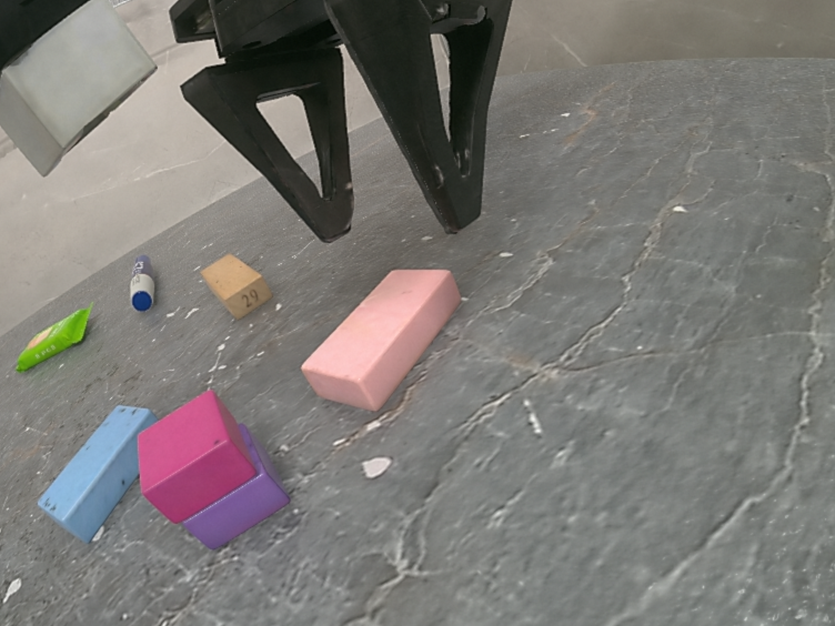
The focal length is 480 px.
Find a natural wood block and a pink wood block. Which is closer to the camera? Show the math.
Natural wood block: pixel (247, 290), depth ~ 24.5 cm
Pink wood block: pixel (366, 379), depth ~ 14.3 cm
Comparison: 14.3 < 24.5
Closer to the camera: pink wood block
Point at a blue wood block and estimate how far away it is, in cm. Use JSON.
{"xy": [78, 503], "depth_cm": 12.2}
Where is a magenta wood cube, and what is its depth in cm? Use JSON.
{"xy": [200, 455], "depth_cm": 10.6}
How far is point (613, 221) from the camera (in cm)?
19.9
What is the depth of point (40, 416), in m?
0.221
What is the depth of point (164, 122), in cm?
57.6
